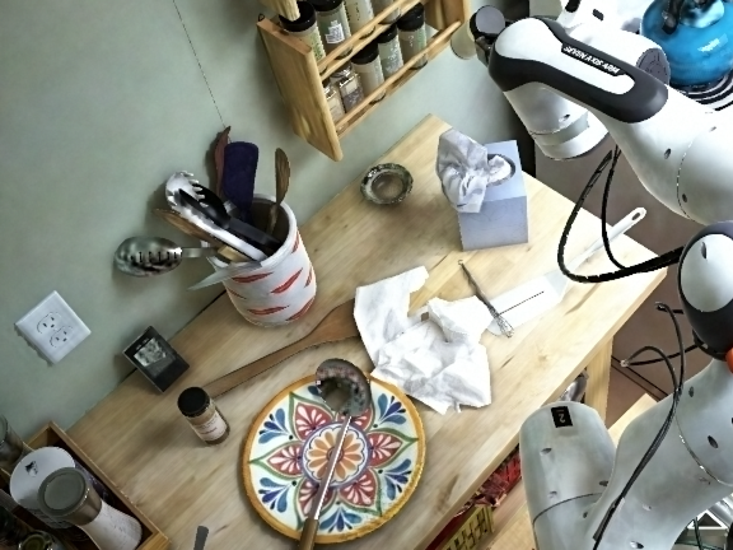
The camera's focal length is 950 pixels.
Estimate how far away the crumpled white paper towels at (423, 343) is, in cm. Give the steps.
Real size ≈ 19.0 cm
Edge pixels: (371, 358), (488, 325)
Size in the image = sqrt((488 - 371)^2 + (358 - 325)^2) = 122 px
Depth = focal length * real size / size in the image = 950 * 19.0 / 122 = 148.0 cm
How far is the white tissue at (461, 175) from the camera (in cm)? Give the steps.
Real size ≈ 13.3 cm
Edge pixels: (461, 132), (461, 212)
Size in the image = 212 - 132 = 80 px
Depth = focal length * real size / size in the image = 950 * 13.3 / 80 = 157.9 cm
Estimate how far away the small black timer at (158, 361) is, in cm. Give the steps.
Real size ≈ 9.1 cm
Edge pixels: (136, 338), (176, 379)
Size in the image = sqrt((176 - 136)^2 + (379 - 338)^2) = 57 px
Depth = focal length * real size / size in the image = 950 * 9.1 / 57 = 151.7 cm
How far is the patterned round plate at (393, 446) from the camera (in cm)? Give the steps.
Real size ≈ 22.8 cm
Edge pixels: (357, 538), (402, 391)
Size in the image = sqrt((402 - 357)^2 + (538 - 391)^2) = 154 px
Depth = focal length * real size / size in the image = 950 * 22.8 / 154 = 140.6 cm
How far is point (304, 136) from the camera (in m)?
1.484
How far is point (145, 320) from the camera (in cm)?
147.3
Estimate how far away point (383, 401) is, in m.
1.438
